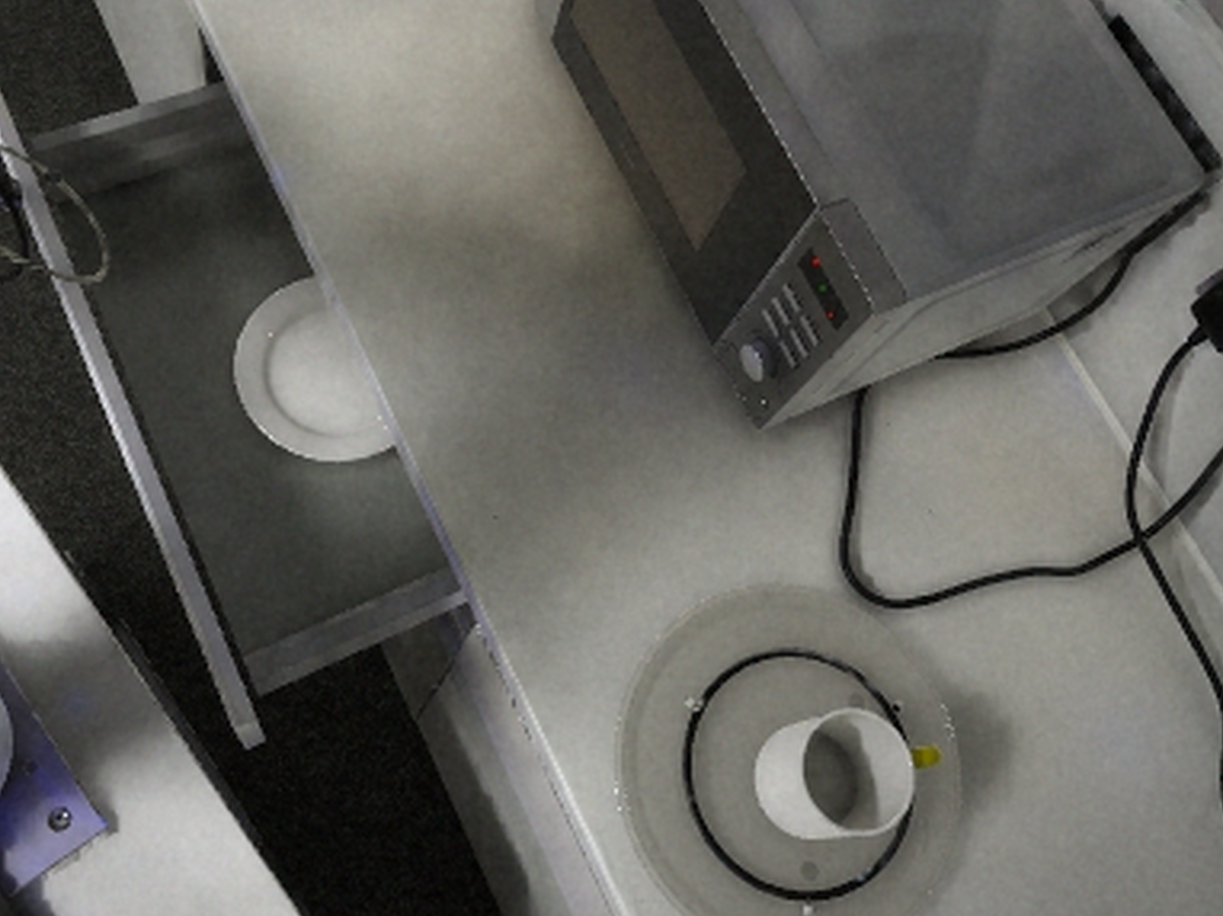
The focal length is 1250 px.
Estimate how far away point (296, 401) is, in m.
1.167
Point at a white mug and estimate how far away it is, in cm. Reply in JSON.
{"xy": [846, 783], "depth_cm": 92.3}
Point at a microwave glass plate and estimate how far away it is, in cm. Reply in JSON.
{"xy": [651, 799], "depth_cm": 90.1}
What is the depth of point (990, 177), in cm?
84.6
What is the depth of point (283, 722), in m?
1.739
